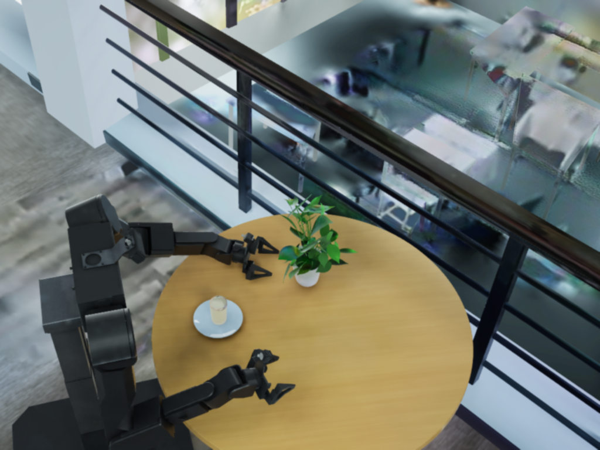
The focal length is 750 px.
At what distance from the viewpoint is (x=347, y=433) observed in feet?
7.058

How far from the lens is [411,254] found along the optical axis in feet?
8.704

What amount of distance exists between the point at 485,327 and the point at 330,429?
3.096ft

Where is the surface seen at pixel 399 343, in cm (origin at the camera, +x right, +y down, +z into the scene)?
(31.5, 37.6, 238.1)

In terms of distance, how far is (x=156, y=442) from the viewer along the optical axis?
1.986 metres

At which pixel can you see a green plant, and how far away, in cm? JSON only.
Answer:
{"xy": [310, 258], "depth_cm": 244.5}

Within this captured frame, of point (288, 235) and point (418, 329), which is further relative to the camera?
point (288, 235)

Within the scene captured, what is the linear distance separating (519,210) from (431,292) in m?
0.399

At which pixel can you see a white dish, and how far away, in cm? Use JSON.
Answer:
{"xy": [202, 324], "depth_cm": 238.9}

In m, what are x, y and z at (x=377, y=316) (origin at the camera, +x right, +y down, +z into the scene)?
(0.254, 0.300, 2.452)

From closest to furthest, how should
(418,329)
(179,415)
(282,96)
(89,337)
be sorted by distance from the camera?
(89,337), (179,415), (418,329), (282,96)

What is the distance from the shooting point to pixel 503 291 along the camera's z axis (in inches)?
105.42

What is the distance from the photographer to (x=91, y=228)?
1.963m

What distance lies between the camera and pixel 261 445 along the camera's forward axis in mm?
2114

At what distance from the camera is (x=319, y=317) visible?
243.9 centimetres

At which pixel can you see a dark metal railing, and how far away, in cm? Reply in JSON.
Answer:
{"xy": [463, 185], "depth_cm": 257.6}

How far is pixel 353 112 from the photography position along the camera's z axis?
2833 millimetres

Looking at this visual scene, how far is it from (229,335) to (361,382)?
0.439m

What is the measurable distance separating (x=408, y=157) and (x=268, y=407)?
1.023 meters

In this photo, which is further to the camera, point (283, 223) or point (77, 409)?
point (283, 223)
